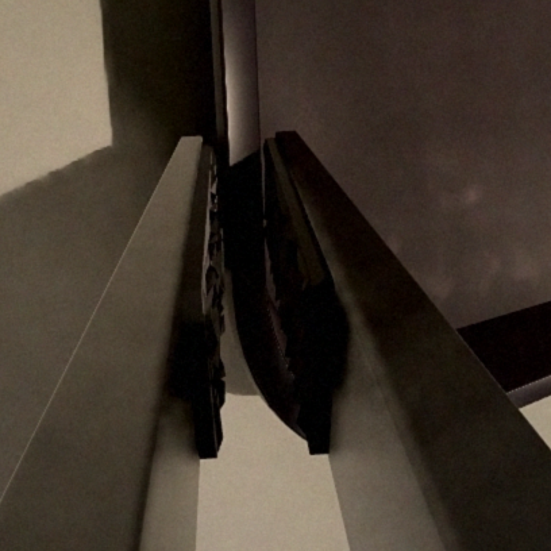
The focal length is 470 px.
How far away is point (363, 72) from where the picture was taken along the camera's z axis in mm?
112

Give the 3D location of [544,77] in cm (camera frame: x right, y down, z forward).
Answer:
(8.1, -6.1, 14.5)

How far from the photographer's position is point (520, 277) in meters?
0.161

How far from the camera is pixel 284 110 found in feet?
0.341

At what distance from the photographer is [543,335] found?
0.158 meters

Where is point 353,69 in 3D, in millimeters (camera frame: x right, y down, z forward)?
(18, -51, 110)

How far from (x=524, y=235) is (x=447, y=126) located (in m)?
0.050

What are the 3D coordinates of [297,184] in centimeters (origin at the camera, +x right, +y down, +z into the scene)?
(0.3, -1.3, 6.3)

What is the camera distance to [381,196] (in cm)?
12.5

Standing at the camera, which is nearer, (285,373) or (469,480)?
(469,480)

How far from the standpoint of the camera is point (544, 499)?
0.026 metres

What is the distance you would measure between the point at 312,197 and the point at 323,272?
1.6 centimetres

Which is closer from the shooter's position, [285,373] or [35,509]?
[35,509]

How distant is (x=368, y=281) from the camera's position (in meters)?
0.042

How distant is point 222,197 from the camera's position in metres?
0.084

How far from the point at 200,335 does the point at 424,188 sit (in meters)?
0.103

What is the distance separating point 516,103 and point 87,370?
0.149m

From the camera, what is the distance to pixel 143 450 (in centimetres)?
2.8

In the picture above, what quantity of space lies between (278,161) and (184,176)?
16 millimetres

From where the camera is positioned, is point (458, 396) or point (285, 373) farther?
point (285, 373)

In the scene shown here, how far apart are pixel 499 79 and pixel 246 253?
0.327 ft
